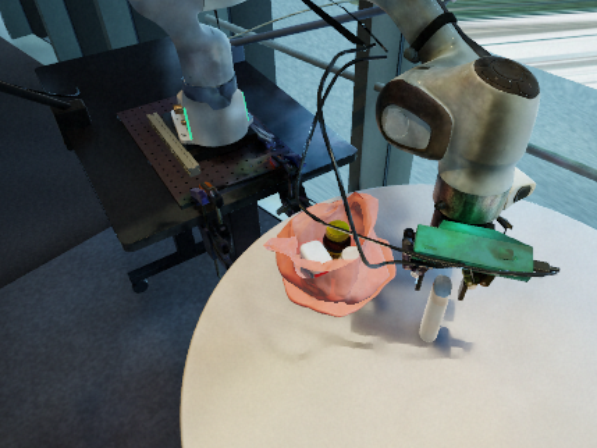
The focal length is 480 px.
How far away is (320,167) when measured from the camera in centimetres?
113.2

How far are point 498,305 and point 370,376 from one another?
275 millimetres

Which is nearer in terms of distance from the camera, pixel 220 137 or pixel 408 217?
pixel 408 217

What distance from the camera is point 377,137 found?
189.7 centimetres

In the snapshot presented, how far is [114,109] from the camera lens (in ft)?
4.428

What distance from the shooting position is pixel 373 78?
1.676 meters

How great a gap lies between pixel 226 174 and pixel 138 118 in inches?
14.37

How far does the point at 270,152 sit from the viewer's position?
1.157m

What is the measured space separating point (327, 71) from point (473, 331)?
523 millimetres

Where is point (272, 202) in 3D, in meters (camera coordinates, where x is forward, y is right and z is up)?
(2.633, -0.145, 0.120)

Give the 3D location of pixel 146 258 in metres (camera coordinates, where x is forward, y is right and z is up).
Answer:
(2.370, -0.745, -0.167)

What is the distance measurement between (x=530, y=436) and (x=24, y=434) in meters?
1.771

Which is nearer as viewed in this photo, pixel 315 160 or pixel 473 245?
pixel 473 245

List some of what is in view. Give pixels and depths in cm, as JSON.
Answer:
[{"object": "small bottle", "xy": [433, 317], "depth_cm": 72.6}]

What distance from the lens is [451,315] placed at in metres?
0.811

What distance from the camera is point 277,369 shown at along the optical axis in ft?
2.425

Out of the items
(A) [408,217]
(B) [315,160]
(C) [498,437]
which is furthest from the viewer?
(B) [315,160]

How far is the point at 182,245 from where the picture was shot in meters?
2.152
